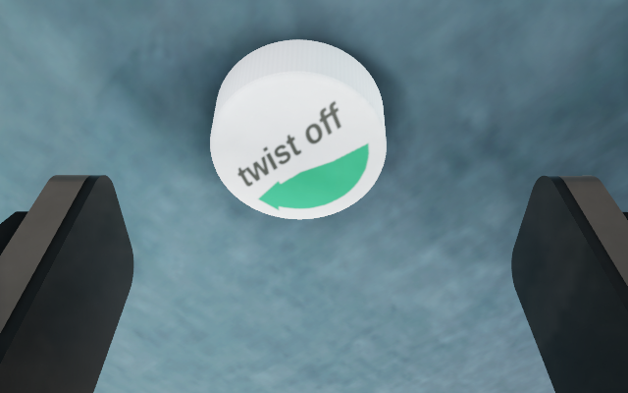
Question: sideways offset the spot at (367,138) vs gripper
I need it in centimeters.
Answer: Right 0.8cm

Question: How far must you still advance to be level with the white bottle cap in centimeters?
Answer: 1.9cm

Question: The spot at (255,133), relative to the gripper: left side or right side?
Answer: Left

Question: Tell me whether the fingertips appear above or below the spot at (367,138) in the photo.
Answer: Below

